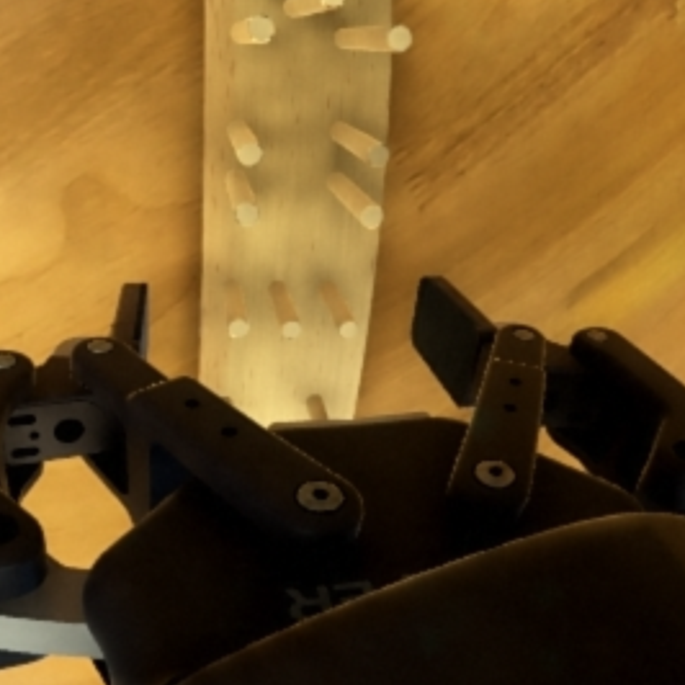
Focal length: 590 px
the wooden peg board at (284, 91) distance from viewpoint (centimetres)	15
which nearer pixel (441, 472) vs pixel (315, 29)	pixel (441, 472)
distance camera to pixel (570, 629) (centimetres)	4
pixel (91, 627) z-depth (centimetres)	6
